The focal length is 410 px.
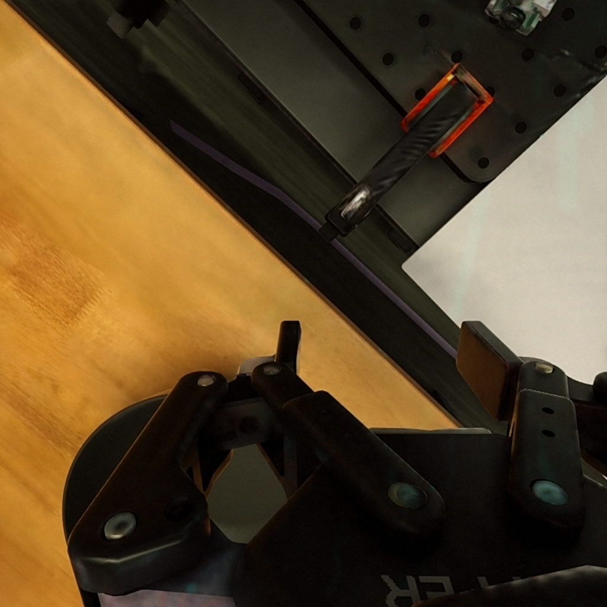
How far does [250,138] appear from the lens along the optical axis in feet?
3.13

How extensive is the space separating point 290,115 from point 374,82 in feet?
0.17

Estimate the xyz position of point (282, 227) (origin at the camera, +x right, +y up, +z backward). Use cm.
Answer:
(-5.1, 18.5, -98.6)

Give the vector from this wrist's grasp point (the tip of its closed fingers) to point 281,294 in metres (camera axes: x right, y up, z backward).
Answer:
(-0.045, 0.019, -0.094)

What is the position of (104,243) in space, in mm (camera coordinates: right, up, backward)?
(-133, 40, -270)

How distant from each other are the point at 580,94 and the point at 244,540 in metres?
0.35

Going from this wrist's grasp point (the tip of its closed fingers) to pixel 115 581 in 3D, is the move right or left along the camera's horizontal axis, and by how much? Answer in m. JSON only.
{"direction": "left", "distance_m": 0.061}

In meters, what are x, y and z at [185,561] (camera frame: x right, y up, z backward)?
(-0.020, -0.045, -0.070)

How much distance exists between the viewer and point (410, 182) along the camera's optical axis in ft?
0.79

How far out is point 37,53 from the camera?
0.825ft

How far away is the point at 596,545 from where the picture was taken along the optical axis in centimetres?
6.8

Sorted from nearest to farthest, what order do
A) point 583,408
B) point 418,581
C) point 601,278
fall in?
point 418,581, point 583,408, point 601,278

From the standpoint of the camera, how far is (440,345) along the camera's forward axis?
39.47 inches

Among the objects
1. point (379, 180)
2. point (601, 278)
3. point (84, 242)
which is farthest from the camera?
point (84, 242)

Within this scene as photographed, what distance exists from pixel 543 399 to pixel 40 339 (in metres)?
0.31

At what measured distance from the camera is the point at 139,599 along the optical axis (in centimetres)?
6.9

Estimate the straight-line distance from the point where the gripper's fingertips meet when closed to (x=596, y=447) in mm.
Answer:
81

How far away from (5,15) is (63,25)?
0.93m

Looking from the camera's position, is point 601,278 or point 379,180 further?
point 601,278

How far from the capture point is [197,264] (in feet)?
0.88

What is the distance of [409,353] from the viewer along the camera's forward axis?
39.91 inches

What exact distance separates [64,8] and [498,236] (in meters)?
1.17

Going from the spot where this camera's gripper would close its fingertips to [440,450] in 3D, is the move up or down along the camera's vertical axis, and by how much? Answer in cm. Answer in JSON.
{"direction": "down", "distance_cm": 1.9}

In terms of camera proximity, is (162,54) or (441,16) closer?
(441,16)

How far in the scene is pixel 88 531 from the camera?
68 mm

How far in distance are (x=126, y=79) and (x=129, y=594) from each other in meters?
1.13
